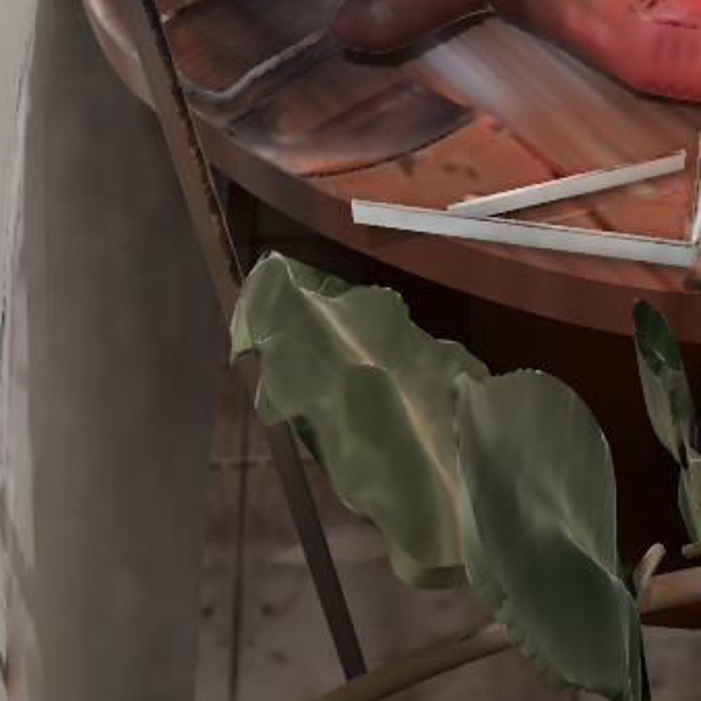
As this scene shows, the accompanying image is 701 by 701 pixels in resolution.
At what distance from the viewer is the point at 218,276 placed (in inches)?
31.12

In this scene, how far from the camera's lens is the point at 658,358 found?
2.172 ft

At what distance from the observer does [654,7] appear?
766mm

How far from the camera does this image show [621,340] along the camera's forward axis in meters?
1.301

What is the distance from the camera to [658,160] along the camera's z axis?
0.765 m

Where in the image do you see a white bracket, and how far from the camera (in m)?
[664, 253], 0.732 m

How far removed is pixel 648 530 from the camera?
1.454m

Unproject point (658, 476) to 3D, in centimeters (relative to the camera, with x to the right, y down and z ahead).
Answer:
(32.3, 12.9, 147.3)

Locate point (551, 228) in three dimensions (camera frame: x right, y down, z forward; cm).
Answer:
(10.9, -6.8, 74.1)

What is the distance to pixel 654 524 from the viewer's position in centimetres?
145.7

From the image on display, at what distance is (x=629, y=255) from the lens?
0.741 m
